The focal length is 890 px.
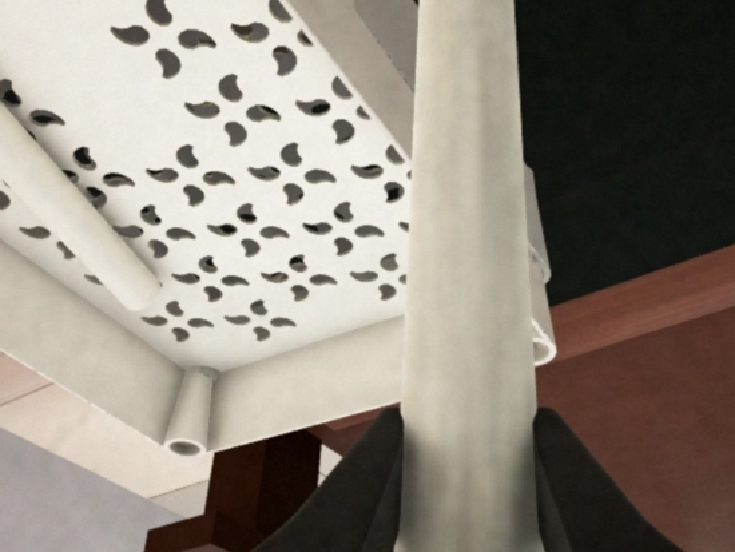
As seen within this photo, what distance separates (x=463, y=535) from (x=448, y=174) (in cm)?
5.2

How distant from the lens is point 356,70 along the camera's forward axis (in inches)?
9.57

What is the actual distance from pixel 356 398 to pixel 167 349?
97 mm

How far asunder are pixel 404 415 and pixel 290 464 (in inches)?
26.13

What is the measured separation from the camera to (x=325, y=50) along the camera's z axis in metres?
0.23

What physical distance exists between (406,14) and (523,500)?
9.50 inches

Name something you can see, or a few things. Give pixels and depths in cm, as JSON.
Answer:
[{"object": "white pole", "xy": [460, 402], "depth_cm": 9.9}]

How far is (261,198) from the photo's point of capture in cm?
33.1

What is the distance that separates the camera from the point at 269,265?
0.36 m

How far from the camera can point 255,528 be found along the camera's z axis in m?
0.69

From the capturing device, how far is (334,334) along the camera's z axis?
39.8cm

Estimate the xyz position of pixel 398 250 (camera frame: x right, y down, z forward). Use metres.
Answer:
(0.013, -0.010, 0.350)

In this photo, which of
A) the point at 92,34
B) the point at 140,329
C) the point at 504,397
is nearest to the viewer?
the point at 504,397

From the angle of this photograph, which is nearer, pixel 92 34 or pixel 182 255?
pixel 92 34

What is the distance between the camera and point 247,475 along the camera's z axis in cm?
72.5

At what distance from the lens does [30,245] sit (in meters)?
0.36

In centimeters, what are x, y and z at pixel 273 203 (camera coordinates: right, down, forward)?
(-3.4, -2.6, 33.3)

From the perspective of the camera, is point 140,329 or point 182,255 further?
point 140,329
